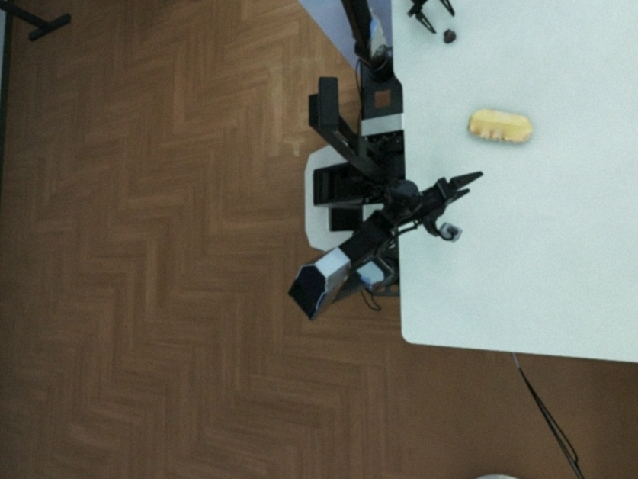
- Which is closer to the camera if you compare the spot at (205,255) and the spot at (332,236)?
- Out of the spot at (205,255) and the spot at (332,236), closest to the camera is the spot at (332,236).
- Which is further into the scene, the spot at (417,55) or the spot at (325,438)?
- Depth comparison of the spot at (417,55) and the spot at (325,438): the farther is the spot at (325,438).
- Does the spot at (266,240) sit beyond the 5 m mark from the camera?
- nope
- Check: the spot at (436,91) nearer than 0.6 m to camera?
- nope
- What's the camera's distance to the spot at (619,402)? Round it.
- In camera coordinates, the spot at (619,402) has a depth of 1.4 m.
